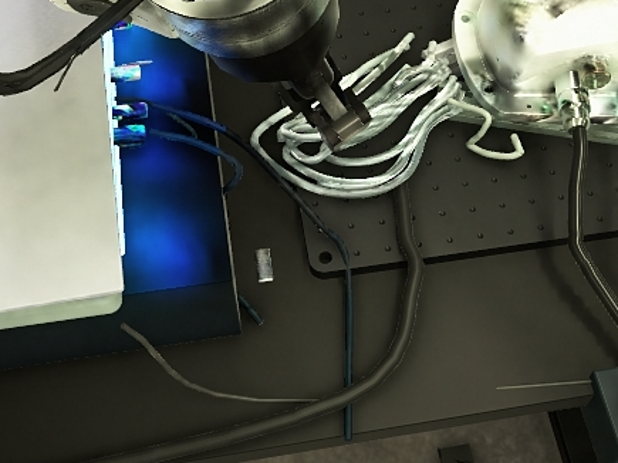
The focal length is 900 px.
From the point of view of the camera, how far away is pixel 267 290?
716 mm

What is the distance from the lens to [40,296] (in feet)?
1.836

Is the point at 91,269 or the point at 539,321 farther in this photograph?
the point at 539,321

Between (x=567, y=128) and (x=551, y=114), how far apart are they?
0.036 metres

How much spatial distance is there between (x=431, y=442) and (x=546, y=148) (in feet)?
2.479

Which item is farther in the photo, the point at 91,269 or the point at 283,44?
the point at 91,269

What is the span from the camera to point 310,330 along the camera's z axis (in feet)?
2.292

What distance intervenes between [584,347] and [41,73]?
0.478 meters

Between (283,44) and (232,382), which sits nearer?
(283,44)

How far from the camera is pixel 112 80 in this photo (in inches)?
26.66

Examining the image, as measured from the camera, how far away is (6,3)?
0.682 m

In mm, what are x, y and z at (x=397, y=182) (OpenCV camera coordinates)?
(72, -40, 729)

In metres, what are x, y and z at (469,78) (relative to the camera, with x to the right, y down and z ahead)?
(0.135, -0.128, 0.748)

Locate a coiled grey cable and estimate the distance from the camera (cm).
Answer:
(348, 188), 73.3 cm

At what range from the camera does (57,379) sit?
0.680 meters

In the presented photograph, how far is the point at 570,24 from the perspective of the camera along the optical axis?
2.240 ft

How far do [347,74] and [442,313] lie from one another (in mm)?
242

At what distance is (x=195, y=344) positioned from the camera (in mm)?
694
